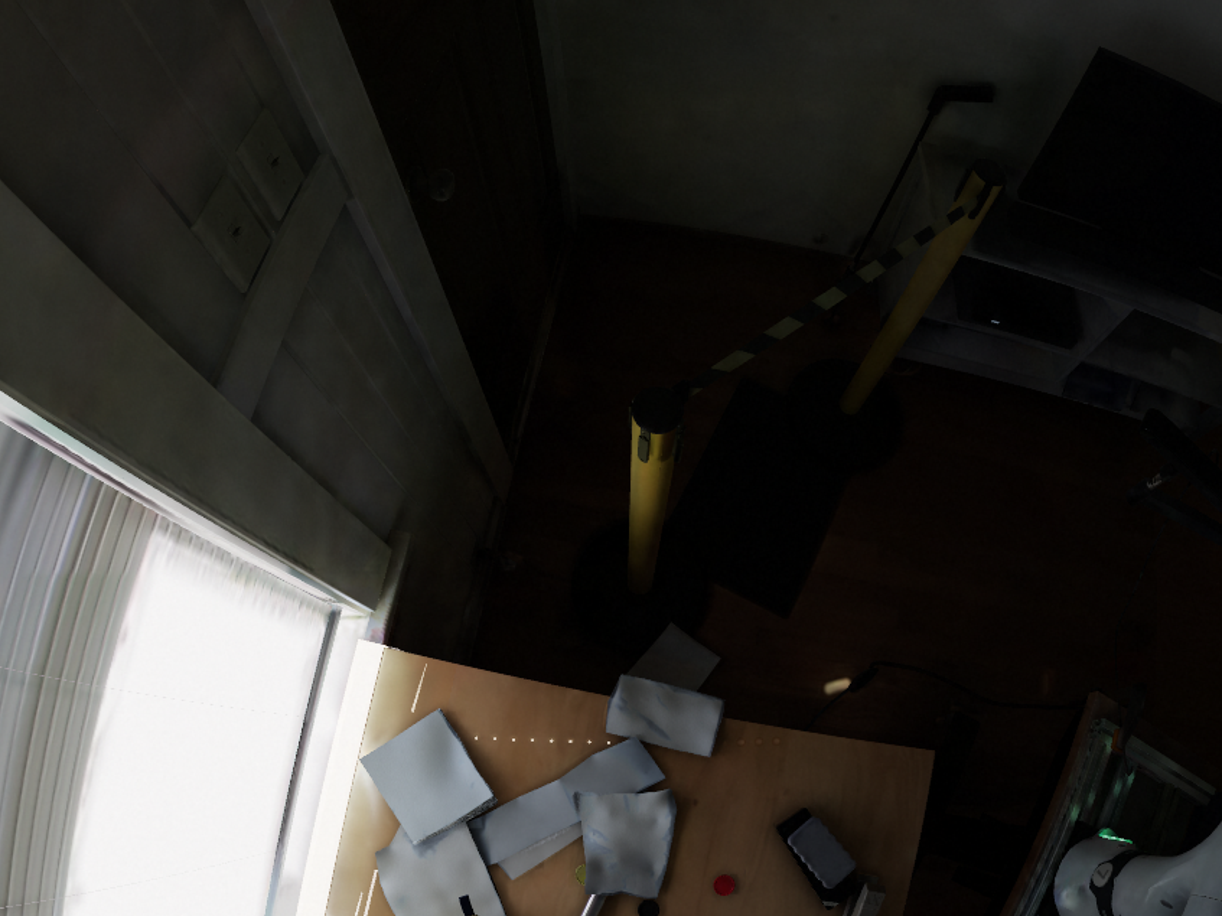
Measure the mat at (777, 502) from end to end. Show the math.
Physical size ≈ 39.3 cm
Opposite edges: (698, 462), (825, 527)
Size in pixels = √((825 - 698)² + (527 - 462)²) = 143 px
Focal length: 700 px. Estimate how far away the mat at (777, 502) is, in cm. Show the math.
Distance = focal length · physical size / size in pixels = 700 · 39.3 / 143 = 192.4 cm
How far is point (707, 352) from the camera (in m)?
1.96
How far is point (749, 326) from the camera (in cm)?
197.2
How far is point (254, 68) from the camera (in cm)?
53.4
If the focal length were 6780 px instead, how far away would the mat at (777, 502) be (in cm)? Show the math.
Distance = focal length · physical size / size in pixels = 6780 · 39.3 / 143 = 1863.3 cm
